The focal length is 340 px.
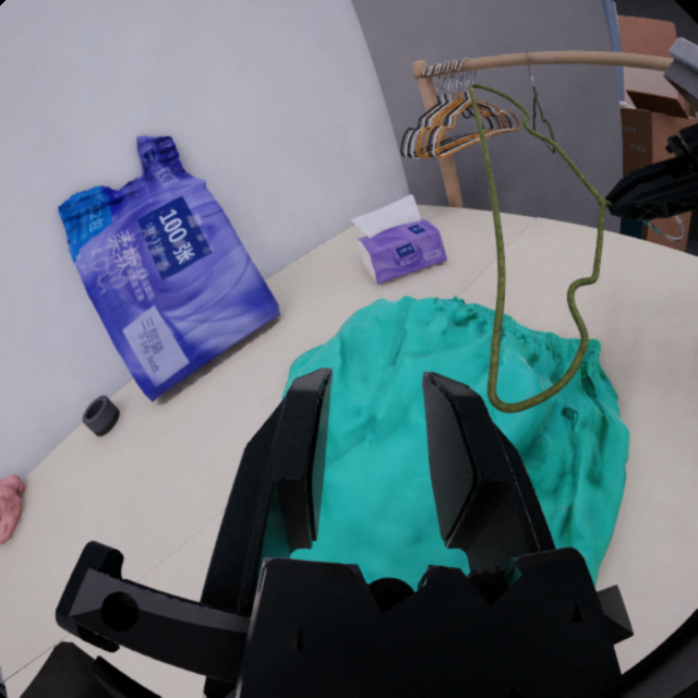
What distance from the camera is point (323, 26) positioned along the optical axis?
20.43 inches

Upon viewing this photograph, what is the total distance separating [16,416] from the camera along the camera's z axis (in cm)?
39.6

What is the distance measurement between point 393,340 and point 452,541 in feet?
0.874

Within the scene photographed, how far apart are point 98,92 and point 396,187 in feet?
2.427

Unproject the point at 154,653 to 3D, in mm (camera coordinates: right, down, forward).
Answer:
(-23, 35, 23)

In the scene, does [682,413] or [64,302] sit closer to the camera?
[682,413]

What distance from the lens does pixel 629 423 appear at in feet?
0.739

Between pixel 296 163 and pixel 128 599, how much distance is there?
2.424 feet

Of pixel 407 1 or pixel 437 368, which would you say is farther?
pixel 407 1

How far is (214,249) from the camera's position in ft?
1.472

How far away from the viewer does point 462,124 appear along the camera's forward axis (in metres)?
0.735

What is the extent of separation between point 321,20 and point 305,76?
175mm

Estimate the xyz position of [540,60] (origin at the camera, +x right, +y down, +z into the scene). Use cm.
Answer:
(32.3, -48.7, 35.4)

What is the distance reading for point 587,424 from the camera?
0.713 ft

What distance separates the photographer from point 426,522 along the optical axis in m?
0.224

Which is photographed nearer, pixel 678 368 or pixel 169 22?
pixel 678 368

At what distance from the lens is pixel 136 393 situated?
504 mm
